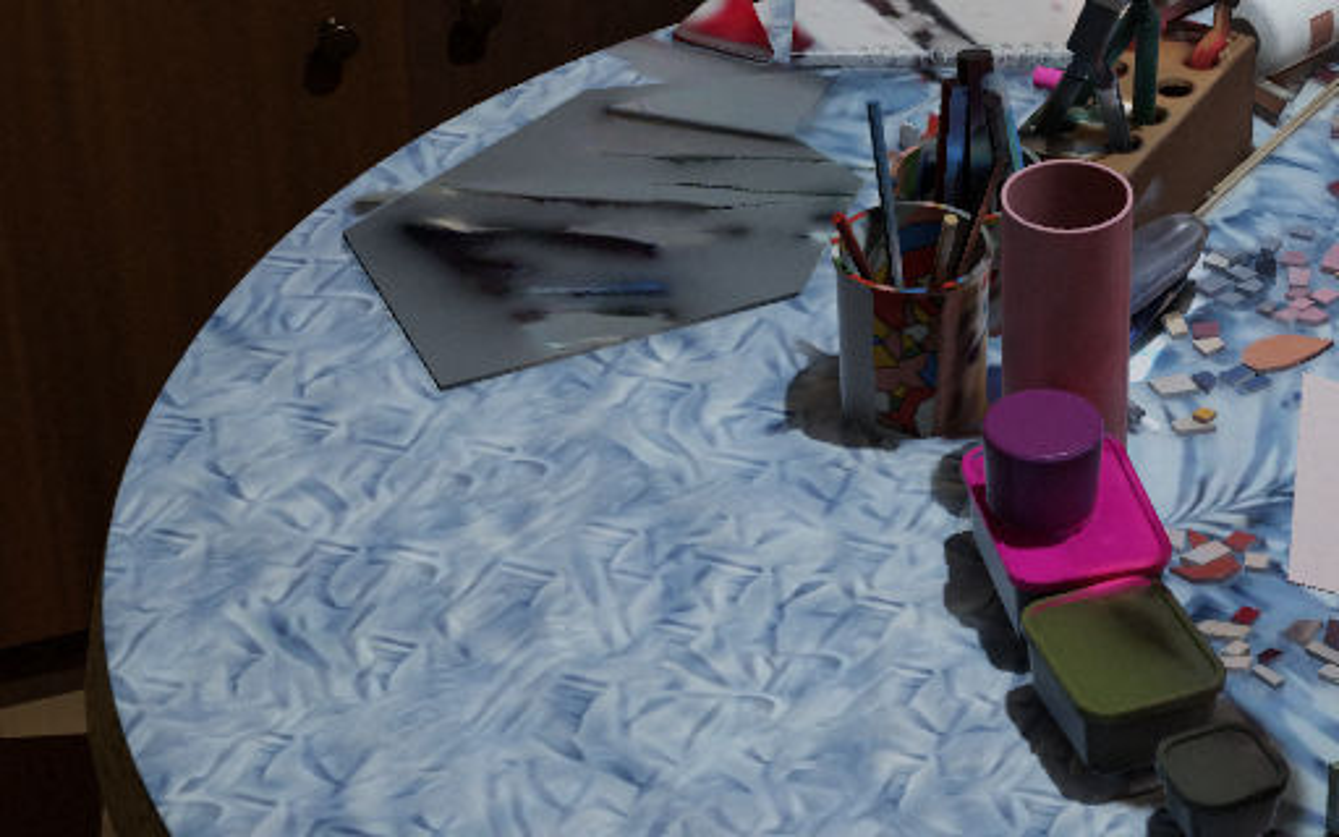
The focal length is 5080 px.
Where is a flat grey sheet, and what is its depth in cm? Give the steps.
Position in the image: (610, 207)
Endpoints: (368, 279), (830, 157)
Apparent size = √((830 - 368)² + (279 - 157)²) = 478 px
Actual size ≈ 31.0 cm
Distance from the camera = focal length · actual size / apparent size = 5080 · 31.0 / 478 = 329.5 cm
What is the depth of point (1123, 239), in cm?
283.5
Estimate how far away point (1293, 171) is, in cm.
319.7
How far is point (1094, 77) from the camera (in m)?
3.04
